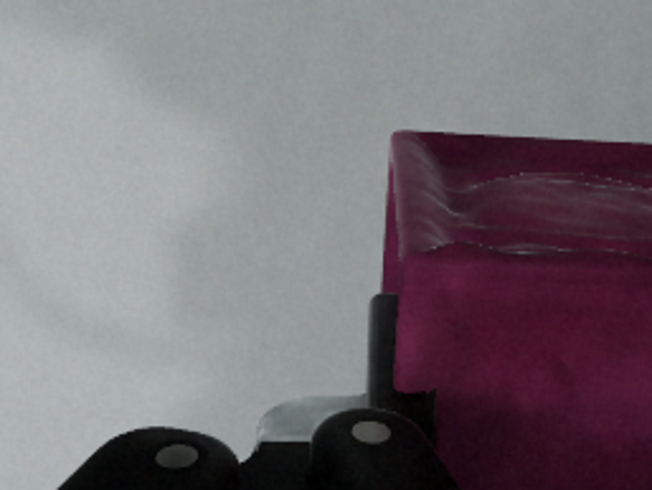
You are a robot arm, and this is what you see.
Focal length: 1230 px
Between point column 622, row 326 and point column 498, row 123, the lens is nearest to point column 622, row 326.
The camera's distance to point column 594, row 333 comes out to 0.14 meters.
The distance from the camera to point column 534, row 247 is 0.14 meters.
The distance between the lens and point column 602, row 354 is 0.14 meters.
